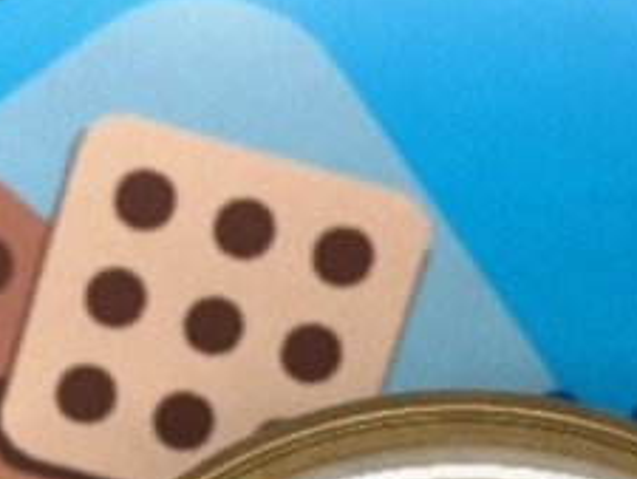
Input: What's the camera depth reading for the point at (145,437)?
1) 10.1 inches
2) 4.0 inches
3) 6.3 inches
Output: 3
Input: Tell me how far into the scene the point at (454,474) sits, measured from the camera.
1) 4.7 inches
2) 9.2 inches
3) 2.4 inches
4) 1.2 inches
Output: 1
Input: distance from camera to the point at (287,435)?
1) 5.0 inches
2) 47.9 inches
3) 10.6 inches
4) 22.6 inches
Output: 1
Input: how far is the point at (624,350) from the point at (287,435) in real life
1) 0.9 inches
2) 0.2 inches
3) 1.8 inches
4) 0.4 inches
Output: 3
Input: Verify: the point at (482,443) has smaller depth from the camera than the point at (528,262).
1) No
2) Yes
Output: 2
